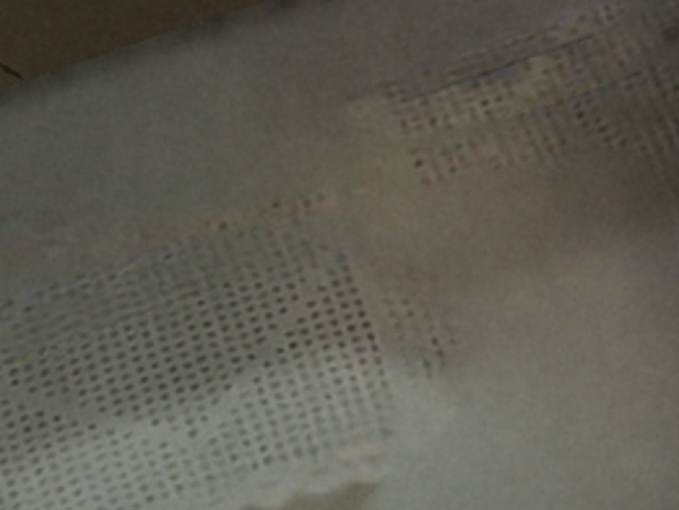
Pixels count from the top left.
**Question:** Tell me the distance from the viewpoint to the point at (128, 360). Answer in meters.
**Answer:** approximately 0.929 meters

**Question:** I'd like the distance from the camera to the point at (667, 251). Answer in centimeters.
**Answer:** approximately 87.4 centimeters

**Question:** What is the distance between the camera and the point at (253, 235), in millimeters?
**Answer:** approximately 926 millimeters

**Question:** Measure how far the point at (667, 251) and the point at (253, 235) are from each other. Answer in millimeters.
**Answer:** approximately 403 millimeters

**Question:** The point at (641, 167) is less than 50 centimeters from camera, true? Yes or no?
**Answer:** no

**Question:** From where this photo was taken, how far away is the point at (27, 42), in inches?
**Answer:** approximately 29.2 inches

